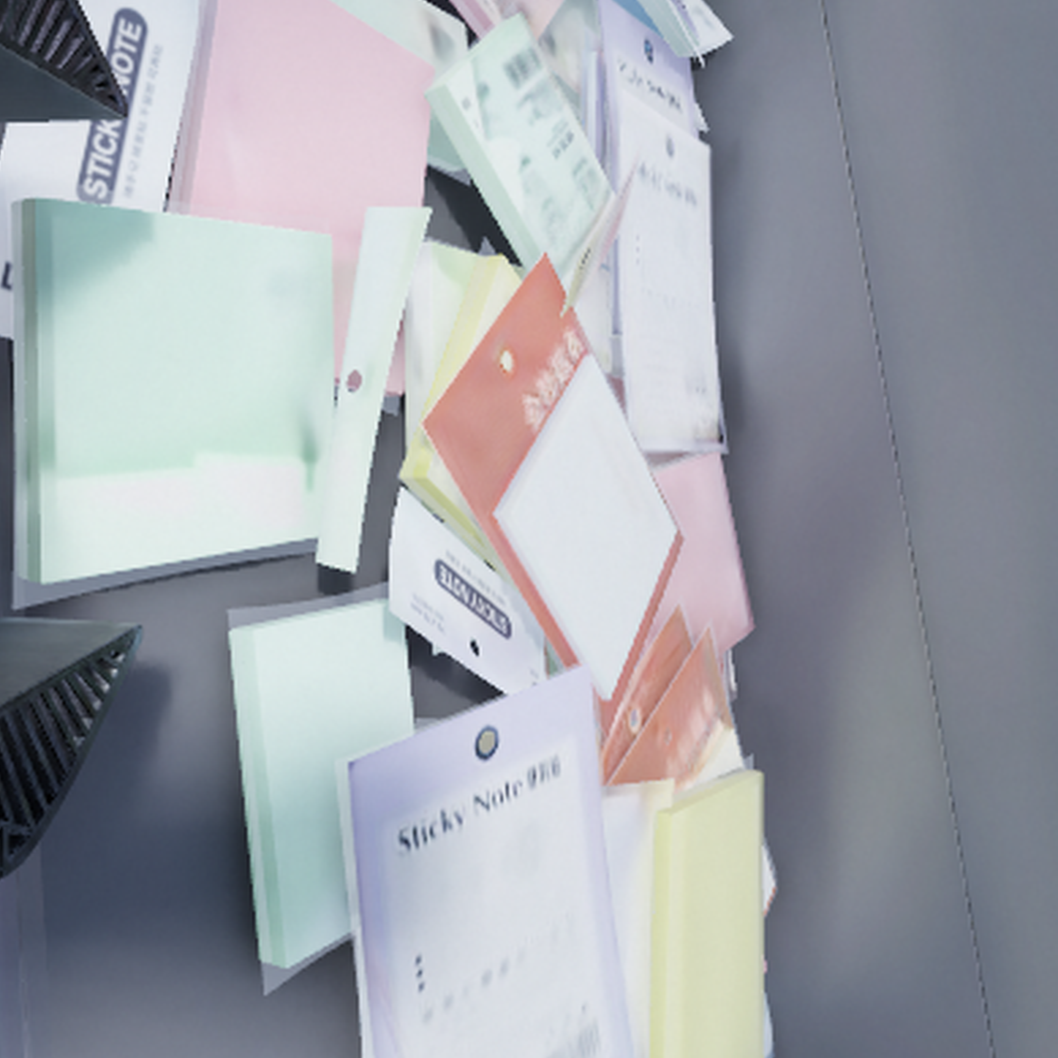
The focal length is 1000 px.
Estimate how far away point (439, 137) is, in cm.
32.1
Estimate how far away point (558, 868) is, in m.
0.286
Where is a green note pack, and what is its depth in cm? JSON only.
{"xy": [240, 431], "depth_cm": 23.3}
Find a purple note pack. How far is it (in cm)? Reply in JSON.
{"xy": [455, 1034], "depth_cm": 25.7}
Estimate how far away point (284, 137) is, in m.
0.257
